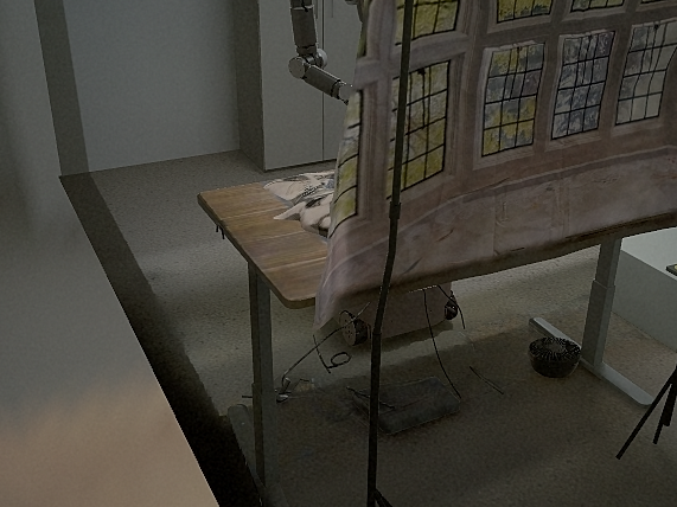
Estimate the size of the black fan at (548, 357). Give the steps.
True span: about 19.9 cm
Endpoints: (528, 357), (580, 357)
Span in pixels = 580 - 528 = 52 px
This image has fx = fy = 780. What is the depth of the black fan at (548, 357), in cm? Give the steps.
Depth = focal length * true span / span in pixels = 780 * 19.9 / 52 = 298.5 cm
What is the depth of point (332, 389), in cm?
296.4
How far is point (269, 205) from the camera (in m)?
2.37
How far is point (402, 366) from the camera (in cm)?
310.6
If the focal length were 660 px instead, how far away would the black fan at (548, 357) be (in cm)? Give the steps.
Depth = focal length * true span / span in pixels = 660 * 19.9 / 52 = 252.6 cm
